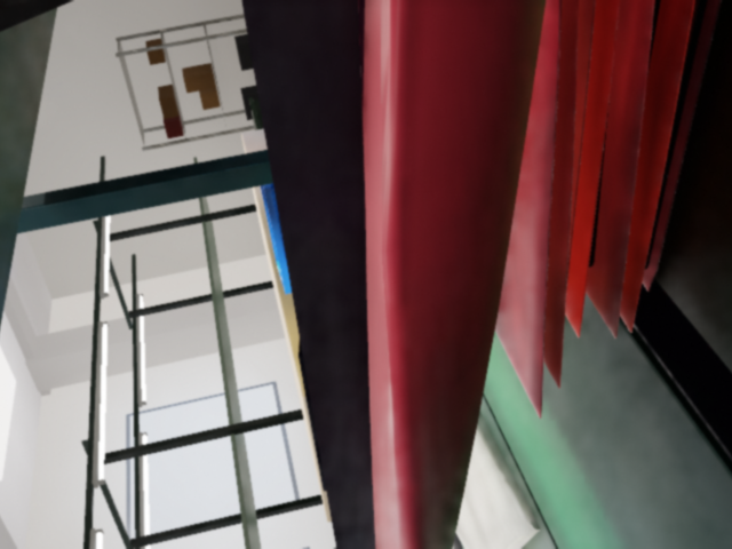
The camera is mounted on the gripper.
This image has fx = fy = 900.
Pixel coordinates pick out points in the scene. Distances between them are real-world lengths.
Q1. How far would I have to move to get from the point at column 524, row 229 to the point at column 544, row 432 in a straight line?
A1. 33.4 centimeters

Q2. How far would I have to move to get from the point at column 543, row 225 to the point at column 571, row 17 in a straight line?
A2. 8.7 centimeters

Q3. How far would I have to move to get from the point at column 525, row 446 to the point at column 644, row 394 in a straight line?
A3. 28.6 centimeters

Q4. Need depth of the point at column 644, row 394 from the camera.
A4. 48.4 centimeters

Q5. Which is more close to camera, the point at column 524, row 229 or the point at column 571, row 17?
A5. the point at column 571, row 17

Q6. Distance of the point at column 4, row 166 from the lens?
A6. 116.8 centimeters

Q7. Guess how far the point at column 543, row 225 is from the lens.
A7. 37.0 centimeters

